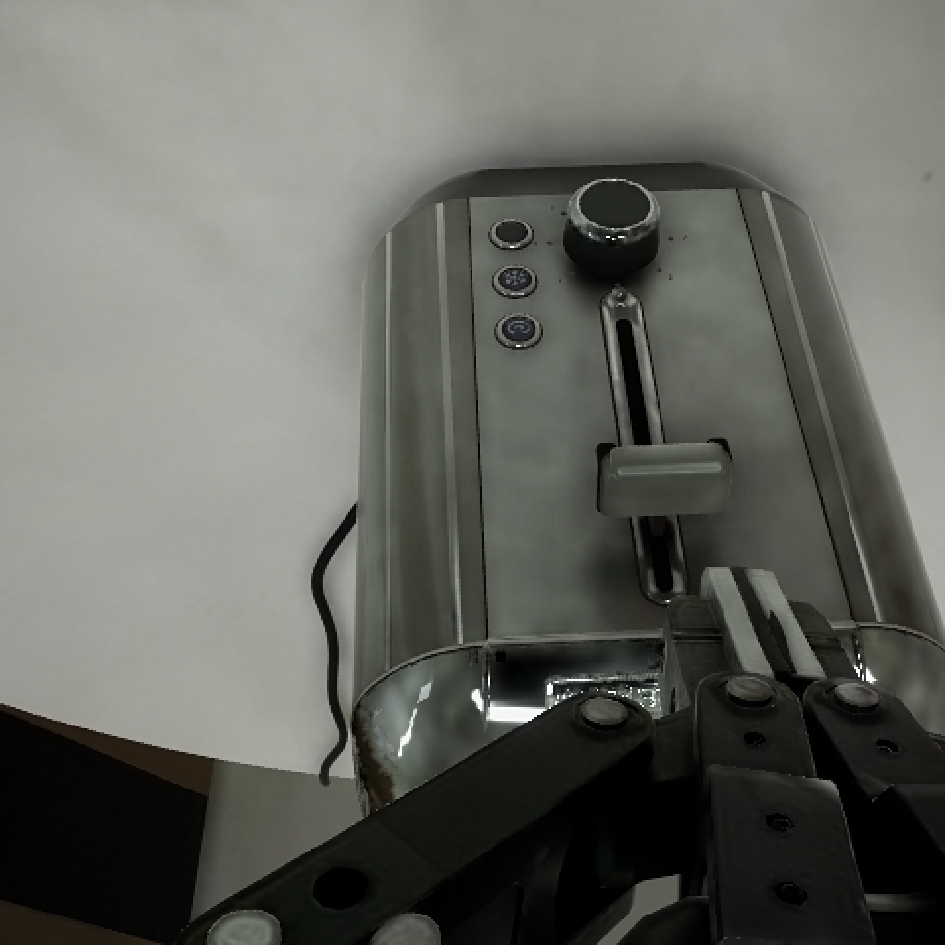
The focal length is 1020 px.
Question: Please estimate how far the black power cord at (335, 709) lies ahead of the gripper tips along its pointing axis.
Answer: 32.7 cm.

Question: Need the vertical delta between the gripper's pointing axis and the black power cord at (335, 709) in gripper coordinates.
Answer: Down 22.5 cm.

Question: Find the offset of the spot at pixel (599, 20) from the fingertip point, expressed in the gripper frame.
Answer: Left 1.7 cm, up 10.5 cm, forward 16.1 cm.

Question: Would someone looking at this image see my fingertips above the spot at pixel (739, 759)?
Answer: Yes.

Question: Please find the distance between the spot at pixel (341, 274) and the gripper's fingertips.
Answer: 22.4 cm.

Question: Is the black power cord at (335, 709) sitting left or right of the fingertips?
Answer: Left.

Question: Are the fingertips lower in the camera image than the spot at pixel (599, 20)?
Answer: Yes.

